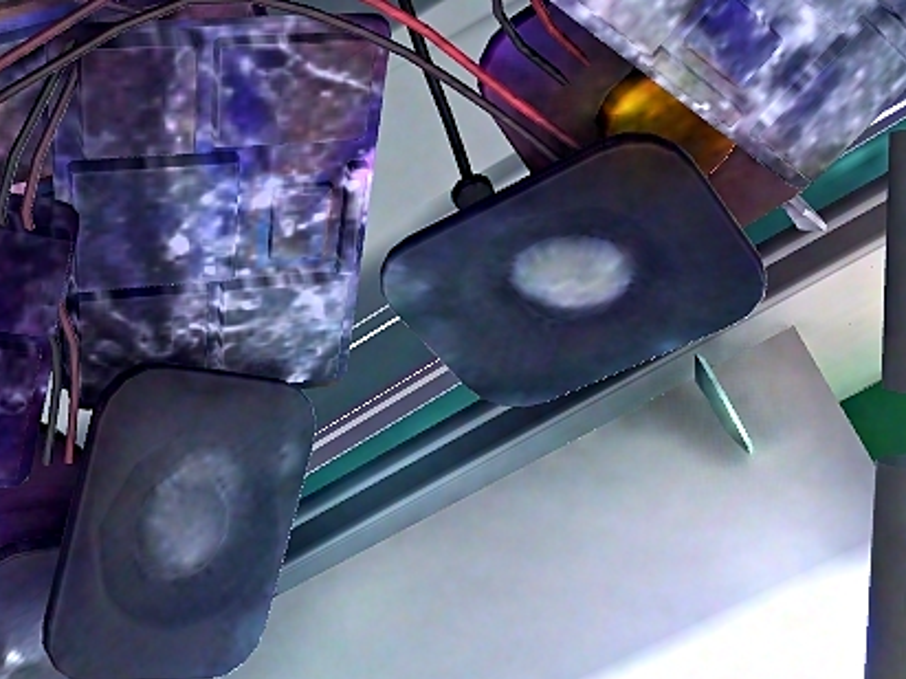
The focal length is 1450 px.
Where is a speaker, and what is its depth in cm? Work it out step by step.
Pixel: (669, 249)
Endpoints: (431, 350), (723, 202)
Span in pixels = sqrt((723 - 431)**2 + (350 - 202)**2) = 327 px
Actual span ~ 4.8 cm
Distance = focal length * actual span / span in pixels = 1450 * 4.8 / 327 = 21.3 cm
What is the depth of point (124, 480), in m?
0.203
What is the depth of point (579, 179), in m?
0.190
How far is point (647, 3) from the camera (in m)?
0.173
